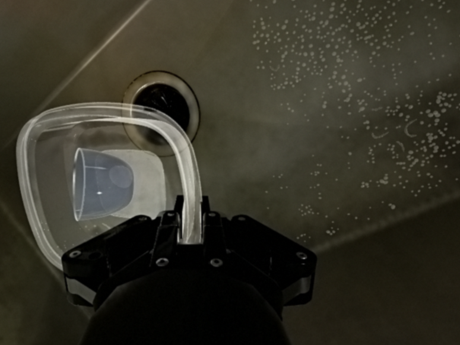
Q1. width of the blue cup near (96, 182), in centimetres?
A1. roughly 5.0 cm

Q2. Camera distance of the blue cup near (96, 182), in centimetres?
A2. roughly 20.1 cm

